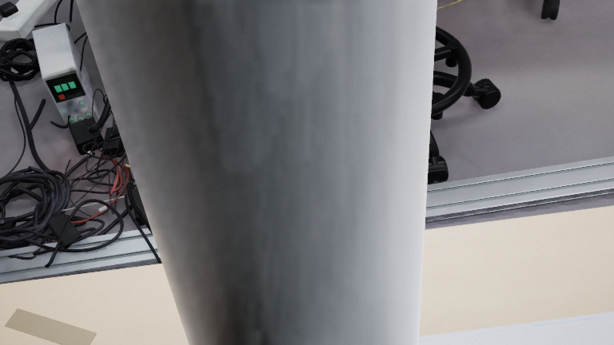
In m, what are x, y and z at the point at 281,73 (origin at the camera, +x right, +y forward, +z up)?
(-0.001, 0.028, 0.004)

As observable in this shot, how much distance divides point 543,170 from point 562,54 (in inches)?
15.76

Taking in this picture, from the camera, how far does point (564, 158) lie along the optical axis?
132.2 centimetres

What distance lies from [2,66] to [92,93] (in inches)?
9.58

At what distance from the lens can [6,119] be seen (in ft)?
5.11

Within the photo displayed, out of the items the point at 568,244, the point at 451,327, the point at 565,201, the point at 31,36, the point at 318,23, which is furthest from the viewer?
the point at 31,36

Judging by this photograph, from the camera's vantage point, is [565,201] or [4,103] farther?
[4,103]

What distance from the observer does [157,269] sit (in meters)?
0.44

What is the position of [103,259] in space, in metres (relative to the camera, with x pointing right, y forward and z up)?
(-0.389, 1.234, -0.166)

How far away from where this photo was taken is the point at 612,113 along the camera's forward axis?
54.80 inches

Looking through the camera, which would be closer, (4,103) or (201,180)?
(201,180)

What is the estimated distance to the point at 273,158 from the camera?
31mm

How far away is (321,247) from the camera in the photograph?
1.37 inches

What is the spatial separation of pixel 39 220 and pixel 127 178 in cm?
19.1

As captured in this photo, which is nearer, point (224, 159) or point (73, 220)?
point (224, 159)

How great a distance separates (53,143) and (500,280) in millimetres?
1292

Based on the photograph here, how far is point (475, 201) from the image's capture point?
1.25 m

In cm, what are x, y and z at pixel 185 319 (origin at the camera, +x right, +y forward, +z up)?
(-0.8, 4.4, -1.0)

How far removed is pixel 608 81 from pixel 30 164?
4.308 ft

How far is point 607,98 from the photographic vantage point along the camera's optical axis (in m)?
1.42

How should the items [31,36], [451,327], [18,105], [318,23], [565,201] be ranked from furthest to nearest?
[31,36] > [18,105] > [565,201] > [451,327] > [318,23]

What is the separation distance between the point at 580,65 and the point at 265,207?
162.0 centimetres

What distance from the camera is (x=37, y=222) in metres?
1.29
